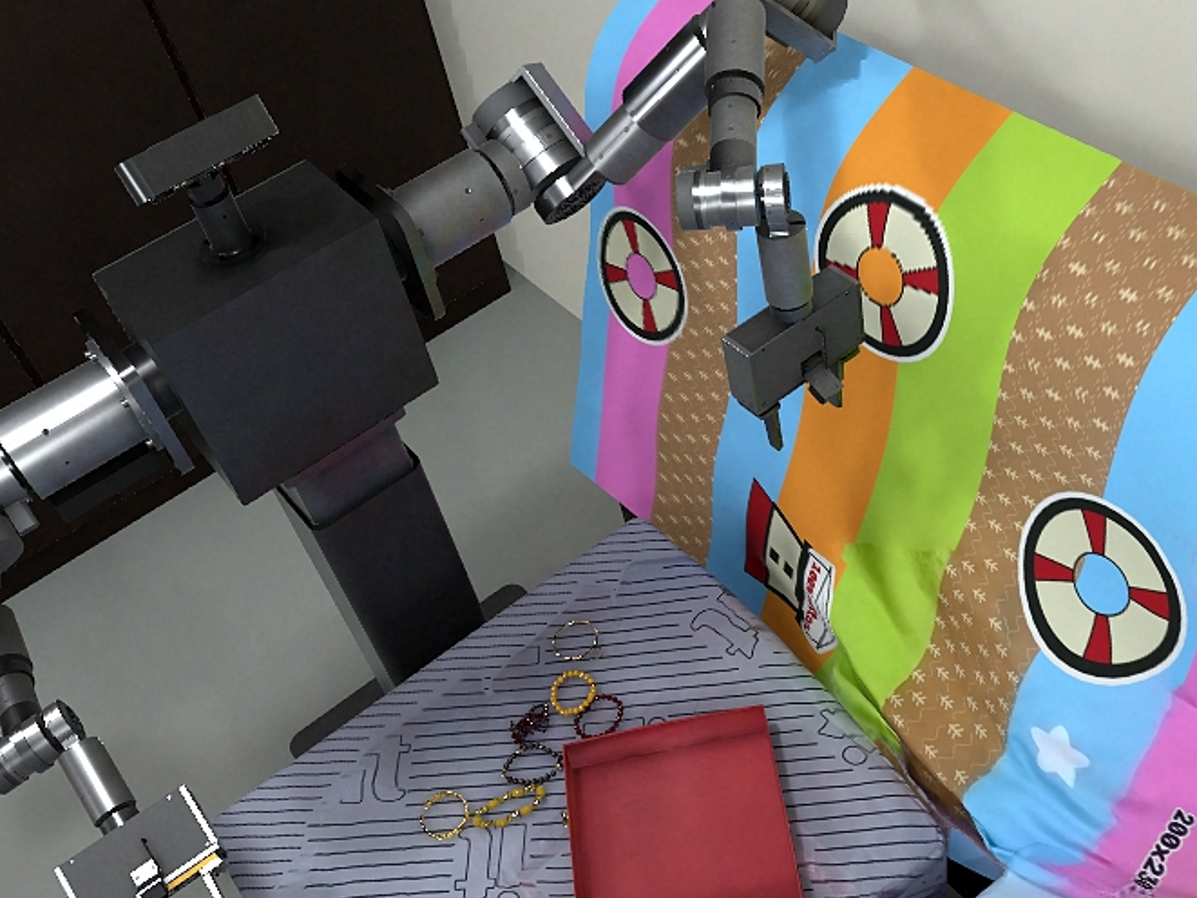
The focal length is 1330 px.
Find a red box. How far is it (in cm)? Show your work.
Position in the image: (670, 875)
Opposite edges: (570, 854), (785, 809)
Apparent size = √((785 − 570)² + (854 − 809)²) = 220 px
True size ≈ 25.3 cm
Depth = focal length × true size ÷ apparent size = 1330 × 25.3 ÷ 220 = 152.9 cm
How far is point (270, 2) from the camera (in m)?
2.336
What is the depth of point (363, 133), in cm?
258.7
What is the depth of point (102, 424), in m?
1.388
